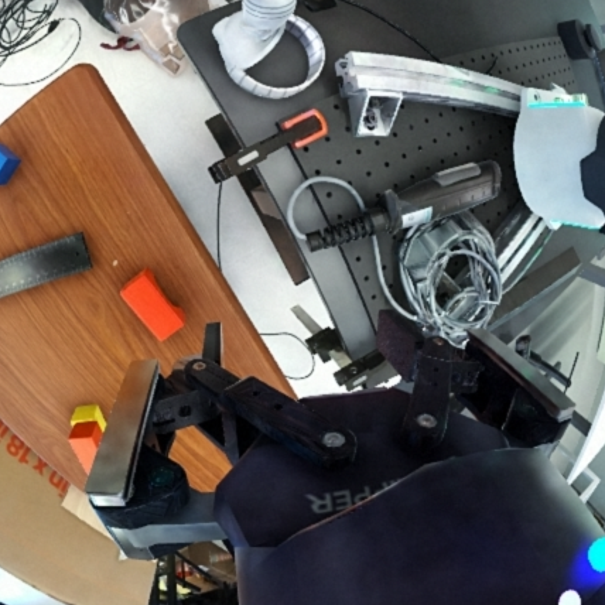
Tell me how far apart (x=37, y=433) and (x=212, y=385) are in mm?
381

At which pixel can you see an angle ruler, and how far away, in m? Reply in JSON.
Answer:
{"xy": [48, 263], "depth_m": 0.238}

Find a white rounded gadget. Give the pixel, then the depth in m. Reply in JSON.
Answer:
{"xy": [260, 37], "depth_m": 0.205}

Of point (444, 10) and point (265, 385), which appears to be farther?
point (444, 10)

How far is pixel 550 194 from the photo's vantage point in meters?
0.29

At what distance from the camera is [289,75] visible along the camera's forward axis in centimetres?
27.6

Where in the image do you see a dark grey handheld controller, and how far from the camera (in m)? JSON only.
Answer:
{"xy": [424, 207], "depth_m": 0.317}

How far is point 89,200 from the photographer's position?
243mm

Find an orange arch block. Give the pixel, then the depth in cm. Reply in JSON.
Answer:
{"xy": [139, 293], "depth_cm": 25.9}

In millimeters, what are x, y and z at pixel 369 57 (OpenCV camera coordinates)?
(72, -224, 245)

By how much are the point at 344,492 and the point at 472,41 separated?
523 mm

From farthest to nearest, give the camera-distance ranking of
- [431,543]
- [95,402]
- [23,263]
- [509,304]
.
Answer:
[509,304], [95,402], [23,263], [431,543]

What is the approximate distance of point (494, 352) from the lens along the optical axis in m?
0.11

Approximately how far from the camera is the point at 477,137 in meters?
0.35

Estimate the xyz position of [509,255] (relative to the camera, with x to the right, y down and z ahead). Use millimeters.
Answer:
(274, -63, 376)

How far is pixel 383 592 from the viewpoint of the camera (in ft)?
0.09

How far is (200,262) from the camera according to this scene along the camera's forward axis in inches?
11.70

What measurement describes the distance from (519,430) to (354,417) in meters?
0.05

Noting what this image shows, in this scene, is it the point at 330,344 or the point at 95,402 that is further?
the point at 330,344

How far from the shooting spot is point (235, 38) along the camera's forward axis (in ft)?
0.69

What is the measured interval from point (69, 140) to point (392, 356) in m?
0.31
